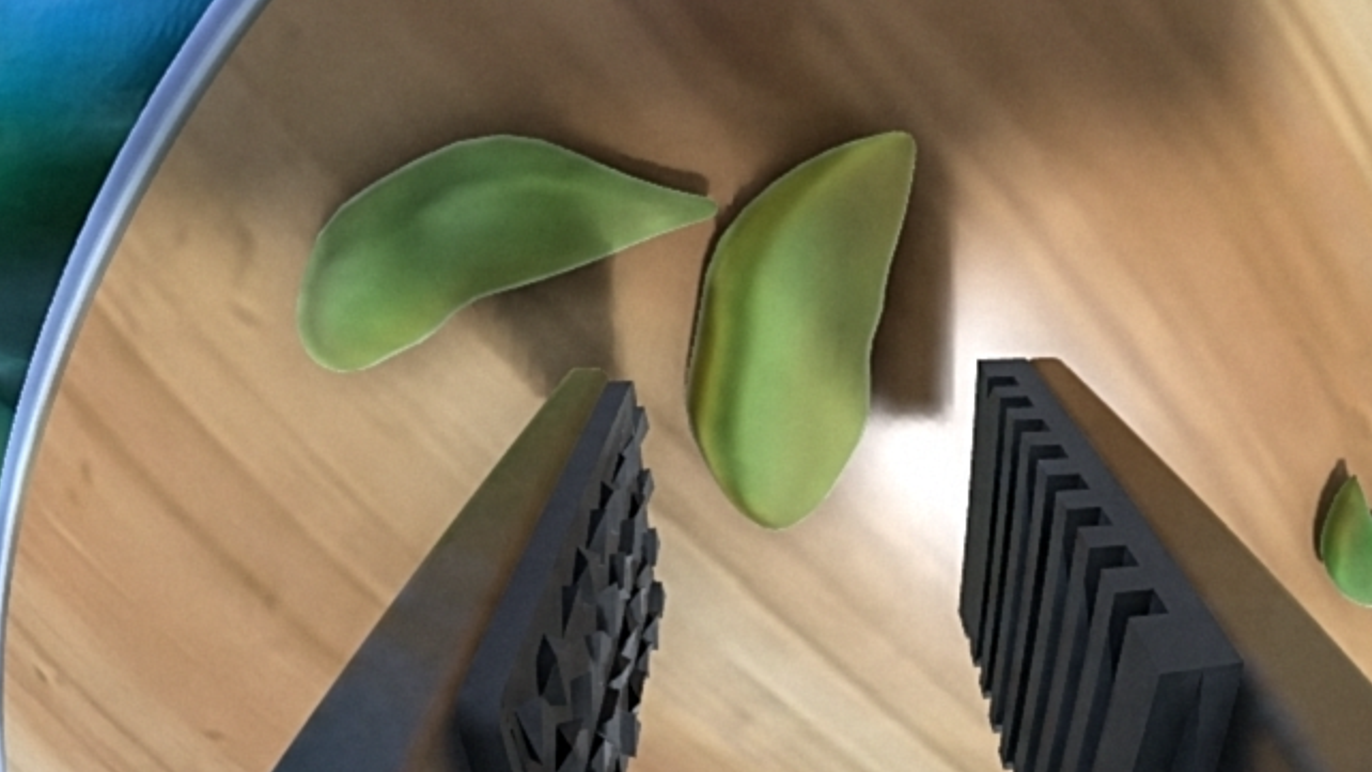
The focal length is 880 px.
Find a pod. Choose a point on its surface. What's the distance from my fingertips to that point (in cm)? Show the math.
Where the fingertips would meet: pixel (819, 499), depth ≈ 7.2 cm
Pod: pixel (828, 223), depth ≈ 7.7 cm
Forward = object depth - fingertip depth = 7.7 - 7.2 = 0.5 cm
Right of the fingertips ≈ 0.1 cm
Down from the fingertips ≈ -2.4 cm
Total distance = √(forward² + right² + down²) = √(0.5² + 0.1² + (-2.4)²) = 2.5 cm
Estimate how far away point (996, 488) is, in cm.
6.2
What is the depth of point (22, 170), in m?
0.134
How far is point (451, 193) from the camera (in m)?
0.075
